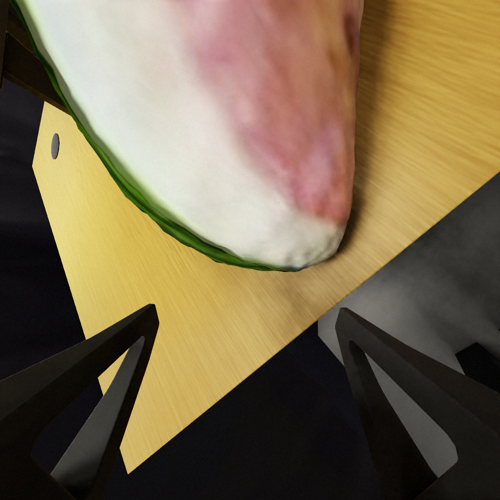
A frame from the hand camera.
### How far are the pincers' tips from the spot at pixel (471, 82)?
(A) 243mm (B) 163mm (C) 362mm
B

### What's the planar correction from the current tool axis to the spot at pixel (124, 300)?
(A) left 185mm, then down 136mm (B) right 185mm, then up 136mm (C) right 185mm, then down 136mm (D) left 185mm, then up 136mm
A

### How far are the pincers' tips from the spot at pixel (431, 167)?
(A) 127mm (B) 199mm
A

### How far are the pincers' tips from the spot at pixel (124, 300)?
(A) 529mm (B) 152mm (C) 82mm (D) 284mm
D

